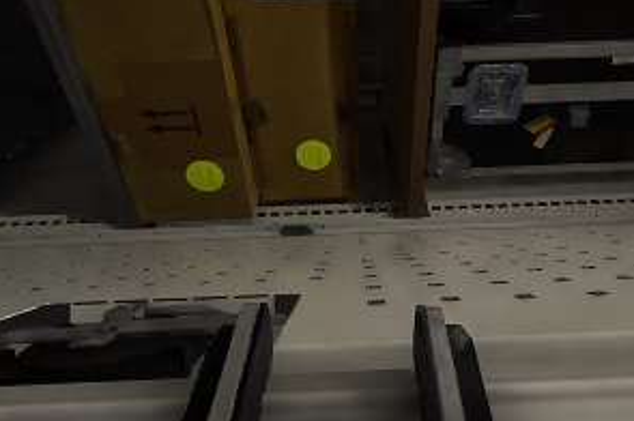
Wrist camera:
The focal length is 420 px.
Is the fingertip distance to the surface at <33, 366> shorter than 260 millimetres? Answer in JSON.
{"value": true}

